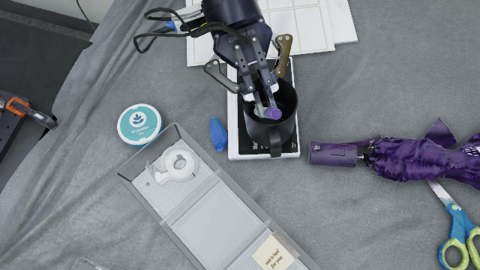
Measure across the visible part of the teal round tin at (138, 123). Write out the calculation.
Actual span ≈ 7.8 cm
Edge pixels: (122, 138), (156, 109)
Span in pixels = √((156 - 122)² + (138 - 109)²) = 45 px
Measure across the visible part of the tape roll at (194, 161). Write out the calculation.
Actual span ≈ 8.1 cm
Edge pixels: (153, 178), (196, 155)
Span in pixels = √((196 - 153)² + (178 - 155)²) = 49 px
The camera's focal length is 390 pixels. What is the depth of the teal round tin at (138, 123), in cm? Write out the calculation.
Depth = focal length × actual span / span in pixels = 390 × 7.8 / 45 = 67.6 cm
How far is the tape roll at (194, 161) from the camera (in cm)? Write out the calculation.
Depth = focal length × actual span / span in pixels = 390 × 8.1 / 49 = 64.5 cm
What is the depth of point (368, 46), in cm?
73.8
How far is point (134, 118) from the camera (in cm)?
69.2
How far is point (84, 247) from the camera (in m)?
0.63
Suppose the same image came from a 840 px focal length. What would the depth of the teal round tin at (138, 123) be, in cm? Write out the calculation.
Depth = focal length × actual span / span in pixels = 840 × 7.8 / 45 = 145.6 cm
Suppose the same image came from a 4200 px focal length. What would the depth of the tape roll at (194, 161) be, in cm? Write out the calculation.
Depth = focal length × actual span / span in pixels = 4200 × 8.1 / 49 = 694.3 cm
